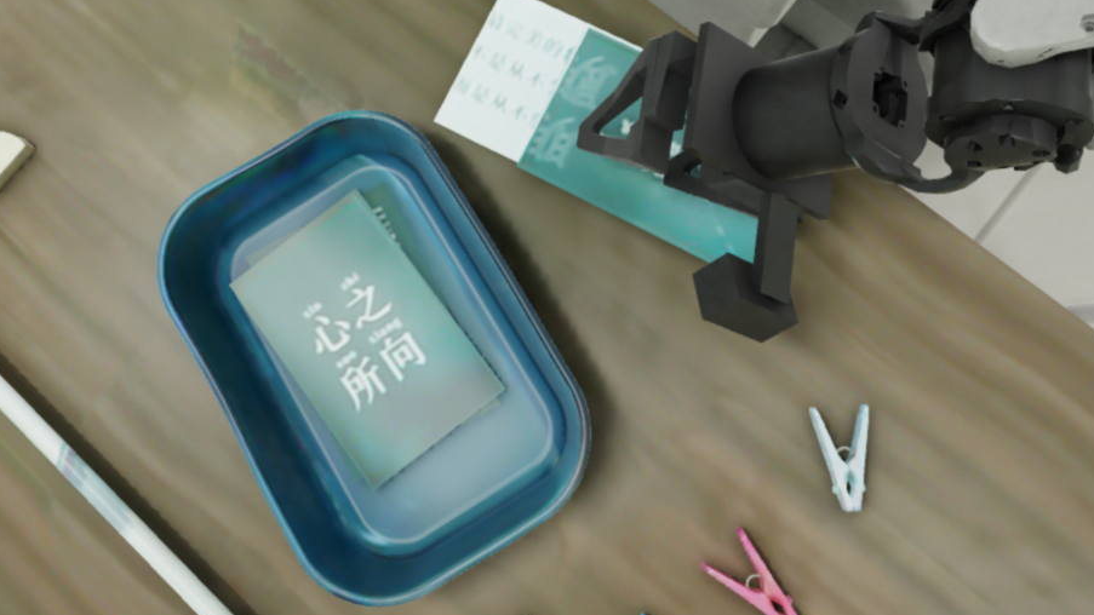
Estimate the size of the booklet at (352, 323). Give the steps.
Actual size ≈ 14.6 cm
Edge pixels: (289, 238), (439, 440)
Size in the image = √((439 − 289)² + (440 − 238)²) = 252 px
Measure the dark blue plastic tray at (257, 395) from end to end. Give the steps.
Actual size ≈ 24.6 cm
Edge pixels: (255, 157), (488, 558)
Size in the image = √((488 − 255)² + (558 − 157)²) = 464 px
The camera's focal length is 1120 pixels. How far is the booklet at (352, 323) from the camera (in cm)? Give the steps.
Depth = focal length × actual size / size in the image = 1120 × 14.6 / 252 = 64.9 cm
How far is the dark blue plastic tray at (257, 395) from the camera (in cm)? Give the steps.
Depth = focal length × actual size / size in the image = 1120 × 24.6 / 464 = 59.4 cm
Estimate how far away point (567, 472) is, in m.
0.580
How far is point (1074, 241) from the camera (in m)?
1.325
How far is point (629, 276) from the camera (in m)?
0.642
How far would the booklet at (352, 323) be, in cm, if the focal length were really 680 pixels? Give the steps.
Depth = focal length × actual size / size in the image = 680 × 14.6 / 252 = 39.4 cm
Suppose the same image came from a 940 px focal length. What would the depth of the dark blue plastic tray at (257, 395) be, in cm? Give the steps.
Depth = focal length × actual size / size in the image = 940 × 24.6 / 464 = 49.8 cm
